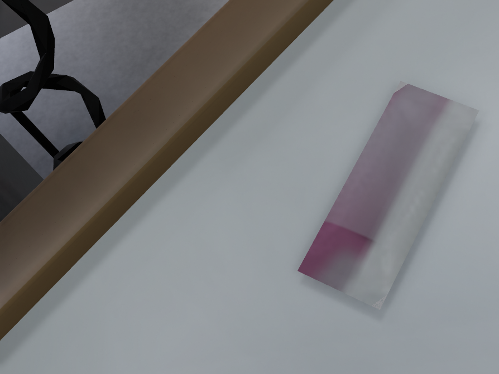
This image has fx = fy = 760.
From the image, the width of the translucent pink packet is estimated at 2.8 centimeters.
